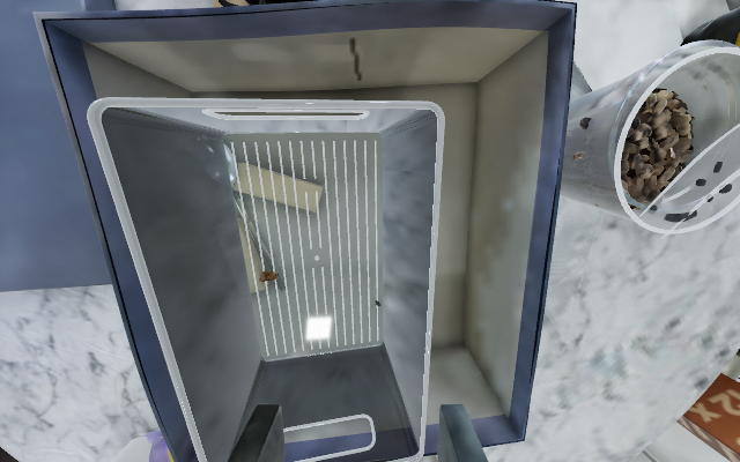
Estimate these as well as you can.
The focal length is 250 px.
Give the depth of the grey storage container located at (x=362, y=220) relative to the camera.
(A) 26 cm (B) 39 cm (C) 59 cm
(A) 26 cm

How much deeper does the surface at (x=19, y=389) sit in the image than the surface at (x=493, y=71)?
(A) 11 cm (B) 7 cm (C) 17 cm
(B) 7 cm

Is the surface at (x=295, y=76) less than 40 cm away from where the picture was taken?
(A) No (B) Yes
(B) Yes

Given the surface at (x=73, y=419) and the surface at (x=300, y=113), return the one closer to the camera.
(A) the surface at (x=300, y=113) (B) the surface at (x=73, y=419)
(A) the surface at (x=300, y=113)

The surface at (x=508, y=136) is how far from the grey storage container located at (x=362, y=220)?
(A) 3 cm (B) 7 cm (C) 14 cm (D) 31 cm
(C) 14 cm

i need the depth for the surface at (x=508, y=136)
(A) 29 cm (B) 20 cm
(B) 20 cm

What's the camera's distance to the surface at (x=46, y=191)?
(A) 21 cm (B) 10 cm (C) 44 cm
(A) 21 cm

